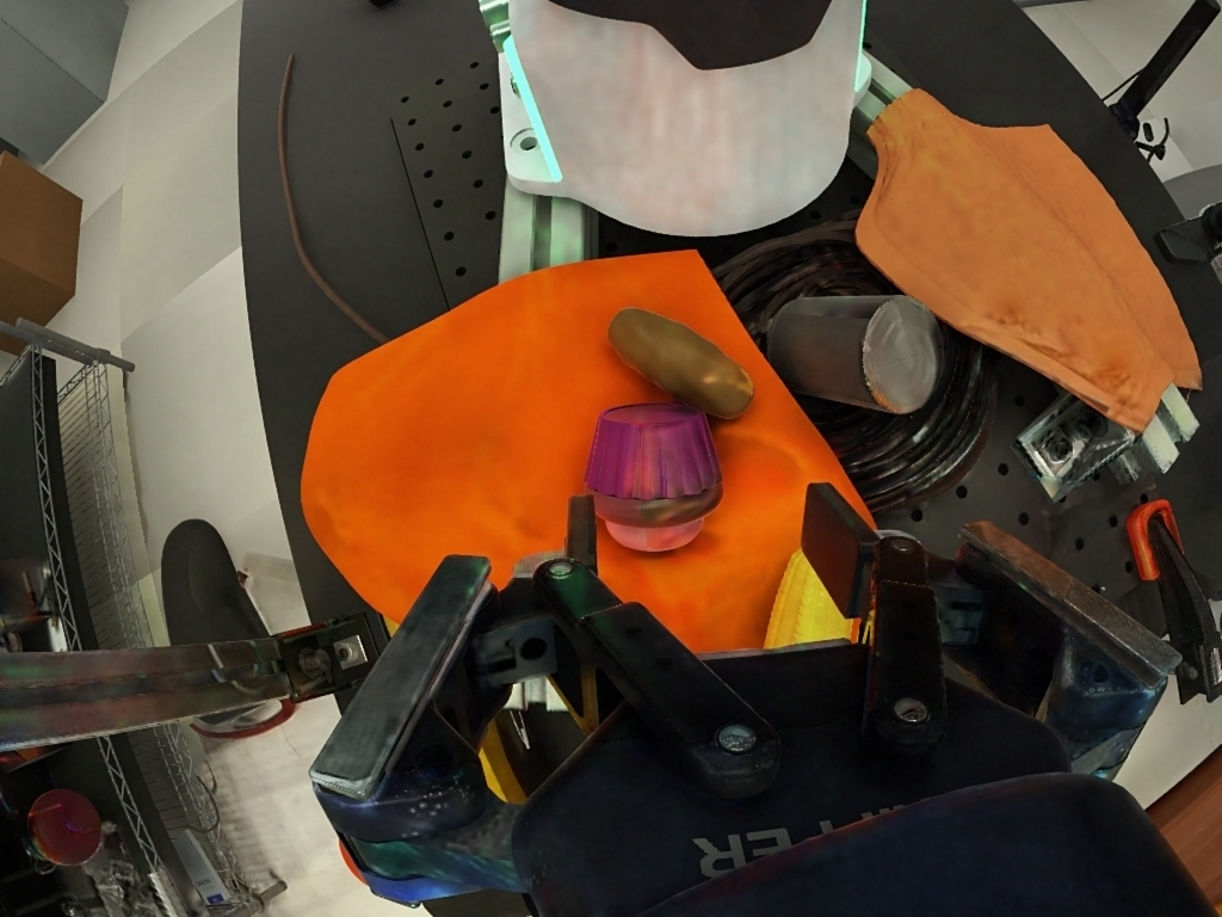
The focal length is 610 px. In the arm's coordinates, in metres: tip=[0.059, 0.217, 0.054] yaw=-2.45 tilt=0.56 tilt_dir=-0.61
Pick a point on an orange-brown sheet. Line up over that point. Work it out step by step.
Orange-brown sheet: pixel (966, 221)
Spot straight below the gripper: (699, 521)
Offset right in the image ≈ 0.128 m
Offset up in the image ≈ 0.116 m
Image right, in the arm's axes = (cos(yaw), sin(yaw)) = (cos(-2.45), sin(-2.45)) = (-0.770, -0.638)
Image up, in the arm's axes = (-sin(yaw), cos(yaw)) = (0.638, -0.770)
Move = offset right * image right + offset up * image up = 0.128 * (-0.770, -0.638) + 0.116 * (0.638, -0.770) = (-0.025, -0.171) m
Target = tip + move = (0.059, 0.217) + (-0.025, -0.171) = (0.034, 0.046) m
Length of the move = sqrt((-0.025)^2 + (-0.171)^2) = 0.173 m
Already lined up (within 0.02 m)? 0.173 >= 0.02, so no
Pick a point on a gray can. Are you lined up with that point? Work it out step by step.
Gray can: pixel (858, 337)
Spot straight below the gripper: (699, 521)
Offset right in the image ≈ 0.059 m
Offset up in the image ≈ 0.056 m
Image right, in the arm's axes = (cos(yaw), sin(yaw)) = (cos(-2.45), sin(-2.45)) = (-0.770, -0.638)
Image up, in the arm's axes = (-sin(yaw), cos(yaw)) = (0.638, -0.770)
Move = offset right * image right + offset up * image up = 0.059 * (-0.770, -0.638) + 0.056 * (0.638, -0.770) = (-0.010, -0.081) m
Target = tip + move = (0.059, 0.217) + (-0.010, -0.081) = (0.049, 0.136) m
Length of the move = sqrt((-0.010)^2 + (-0.081)^2) = 0.082 m
Lined up (within 0.02 m)? 0.082 >= 0.02, so no
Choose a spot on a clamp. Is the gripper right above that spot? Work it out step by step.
Clamp: pixel (1155, 528)
Spot straight below the gripper: (699, 521)
Offset right in the image ≈ 0.229 m
Offset up in the image ≈ -0.022 m
Image right, in the arm's axes = (cos(yaw), sin(yaw)) = (cos(-2.45), sin(-2.45)) = (-0.770, -0.638)
Image up, in the arm's axes = (-sin(yaw), cos(yaw)) = (0.638, -0.770)
Move = offset right * image right + offset up * image up = 0.229 * (-0.770, -0.638) + (-0.022) * (0.638, -0.770) = (-0.190, -0.129) m
Target = tip + move = (0.059, 0.217) + (-0.190, -0.129) = (-0.131, 0.088) m
Length of the move = sqrt((-0.190)^2 + (-0.129)^2) = 0.230 m
Lined up (within 0.02 m)? 0.230 >= 0.02, so no
